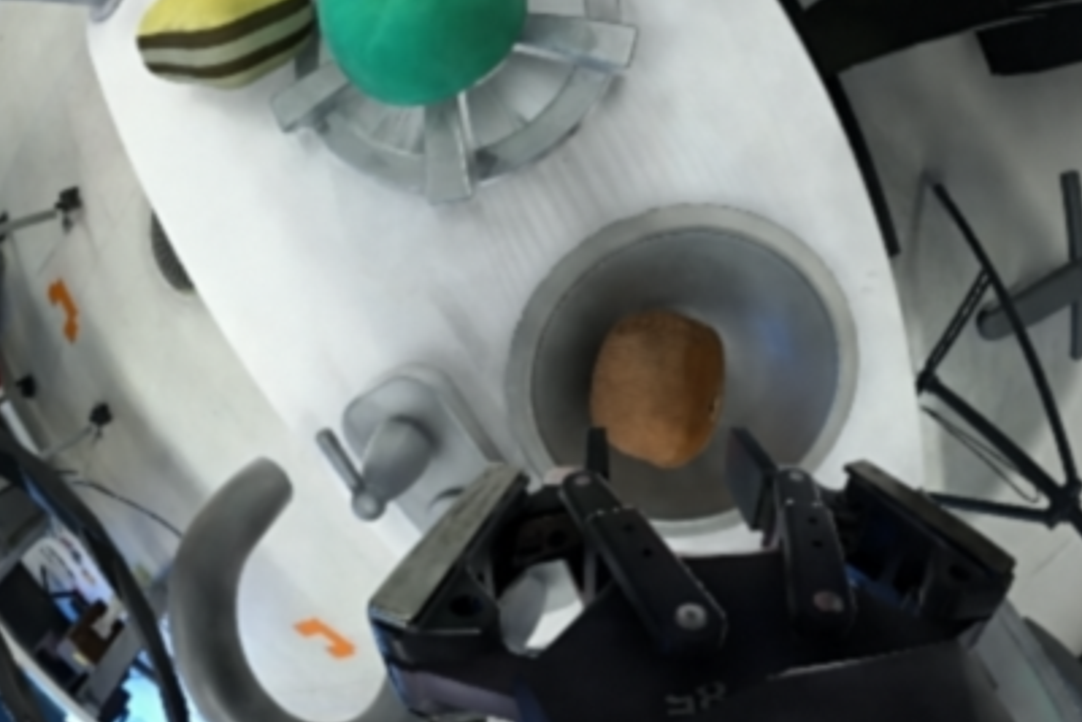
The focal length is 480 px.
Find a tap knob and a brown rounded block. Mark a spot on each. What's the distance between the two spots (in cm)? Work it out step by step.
Tap knob: pixel (390, 477), depth: about 17.6 cm
Brown rounded block: pixel (672, 388), depth: about 19.2 cm
Difference across the image: about 11.6 cm
Depth difference = 19.2 - 17.6 = 1.6 cm
Distance = sqrt(difference across the image^2 + depth difference^2) = sqrt(11.6^2 + 1.6^2) = 11.7 cm
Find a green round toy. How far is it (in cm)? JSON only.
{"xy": [396, 22], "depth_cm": 8.7}
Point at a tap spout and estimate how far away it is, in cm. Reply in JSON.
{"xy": [215, 671], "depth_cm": 7.8}
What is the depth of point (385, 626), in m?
0.072
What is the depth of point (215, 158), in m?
0.166
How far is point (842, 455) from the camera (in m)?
0.219
